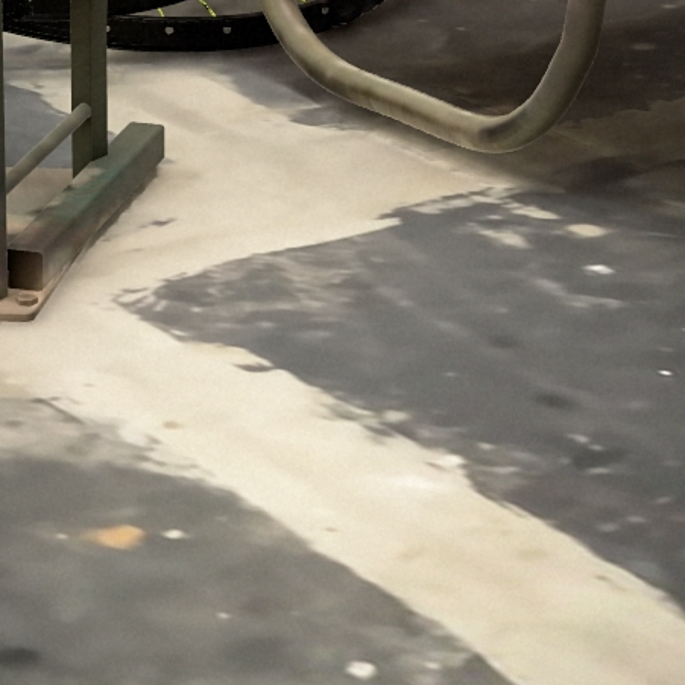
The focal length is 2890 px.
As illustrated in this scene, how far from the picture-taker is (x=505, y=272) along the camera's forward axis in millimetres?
1820

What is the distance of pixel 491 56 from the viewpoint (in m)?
2.257

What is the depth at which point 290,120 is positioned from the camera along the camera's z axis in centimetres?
209.7

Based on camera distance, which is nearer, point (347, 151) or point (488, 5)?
point (347, 151)

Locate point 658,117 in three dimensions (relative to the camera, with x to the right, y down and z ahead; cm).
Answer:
(23.2, -16.5, 212.2)

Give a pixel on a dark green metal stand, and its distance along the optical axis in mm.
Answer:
(28, 211), 1887 mm

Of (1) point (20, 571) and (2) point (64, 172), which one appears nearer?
(1) point (20, 571)

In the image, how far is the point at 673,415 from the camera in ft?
5.309

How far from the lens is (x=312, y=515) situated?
4.887 feet

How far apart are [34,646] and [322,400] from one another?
1.061 ft

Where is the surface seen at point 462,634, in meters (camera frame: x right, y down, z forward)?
(0.057, 0.138, 1.374)

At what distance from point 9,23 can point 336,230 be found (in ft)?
1.484

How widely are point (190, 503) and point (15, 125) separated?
0.642 meters

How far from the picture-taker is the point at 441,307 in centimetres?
176.2

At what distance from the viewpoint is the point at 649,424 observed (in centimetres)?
160.6

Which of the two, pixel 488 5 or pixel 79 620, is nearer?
pixel 79 620

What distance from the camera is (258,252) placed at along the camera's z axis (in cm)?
184.3

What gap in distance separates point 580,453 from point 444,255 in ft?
1.006
